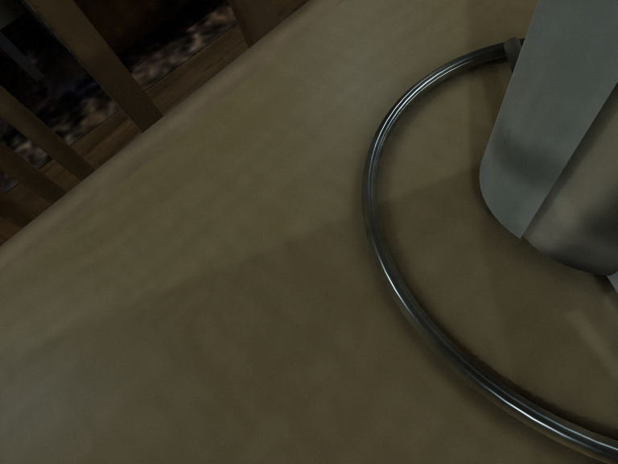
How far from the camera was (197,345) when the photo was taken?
10.6 centimetres

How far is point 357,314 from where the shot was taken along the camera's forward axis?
0.101 m

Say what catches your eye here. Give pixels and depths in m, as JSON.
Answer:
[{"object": "chair", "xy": [109, 69], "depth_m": 0.378}]

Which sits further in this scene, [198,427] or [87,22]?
[87,22]

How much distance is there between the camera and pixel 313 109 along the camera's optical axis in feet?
0.464

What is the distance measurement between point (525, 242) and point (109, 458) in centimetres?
13.0

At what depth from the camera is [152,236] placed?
0.419 ft

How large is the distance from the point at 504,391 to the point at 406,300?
0.029 metres

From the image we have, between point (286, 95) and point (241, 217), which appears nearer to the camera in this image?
point (241, 217)

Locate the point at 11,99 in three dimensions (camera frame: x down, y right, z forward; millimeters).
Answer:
(-136, -305, 363)

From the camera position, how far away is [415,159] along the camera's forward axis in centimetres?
12.1

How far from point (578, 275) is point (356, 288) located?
0.059 m

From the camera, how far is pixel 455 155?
119mm

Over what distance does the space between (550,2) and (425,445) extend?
9.1cm

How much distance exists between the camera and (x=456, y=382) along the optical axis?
88 mm

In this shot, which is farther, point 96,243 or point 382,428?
point 96,243

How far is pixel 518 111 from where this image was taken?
7.0 cm

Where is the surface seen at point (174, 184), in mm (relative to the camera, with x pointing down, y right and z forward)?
(-18, -52, 137)
